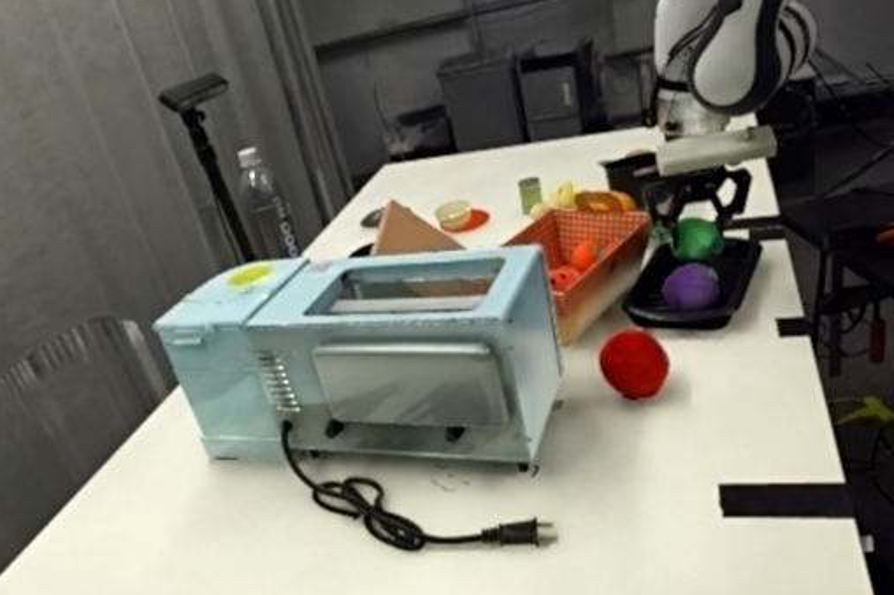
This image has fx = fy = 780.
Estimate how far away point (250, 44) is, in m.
2.611
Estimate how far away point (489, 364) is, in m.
0.766
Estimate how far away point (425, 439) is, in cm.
87.0
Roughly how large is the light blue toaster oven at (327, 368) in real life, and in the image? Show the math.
Physical size ≈ 47.4 cm
Edges: (177, 377), (561, 356)
Apparent size = √((561 − 177)² + (377 − 356)²) = 385 px
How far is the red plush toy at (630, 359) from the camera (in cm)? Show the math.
Physical size ≈ 8.2 cm
Edges: (609, 338), (660, 389)
Apparent size = √((660 − 609)² + (389 − 338)²) = 72 px
Distance from the camera = focal length × physical size ÷ apparent size = 780 × 8.2 ÷ 72 = 88.8 cm
